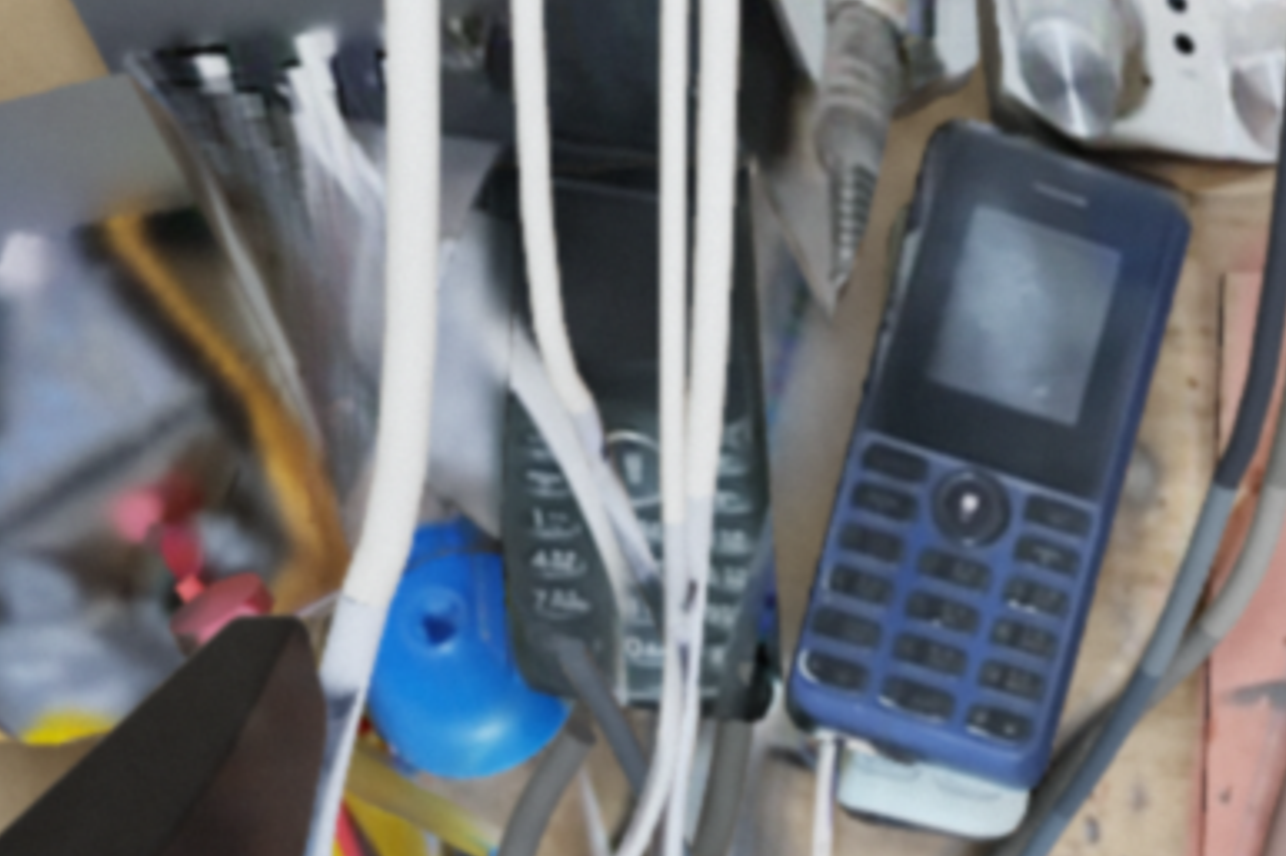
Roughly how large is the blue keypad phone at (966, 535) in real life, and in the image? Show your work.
Physical span ≈ 12.1 cm
Opposite edges: (905, 765), (1069, 150)
Apparent span = sqrt((1069 - 905)^2 + (765 - 150)^2) = 636 px
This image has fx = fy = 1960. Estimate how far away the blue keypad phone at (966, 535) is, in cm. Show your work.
Distance = focal length * physical span / apparent span = 1960 * 12.1 / 636 = 37.3 cm
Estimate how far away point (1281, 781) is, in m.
0.388
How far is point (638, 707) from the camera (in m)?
0.371
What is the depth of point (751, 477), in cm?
38.3
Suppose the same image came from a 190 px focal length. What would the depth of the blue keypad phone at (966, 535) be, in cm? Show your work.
Distance = focal length * physical span / apparent span = 190 * 12.1 / 636 = 3.6 cm
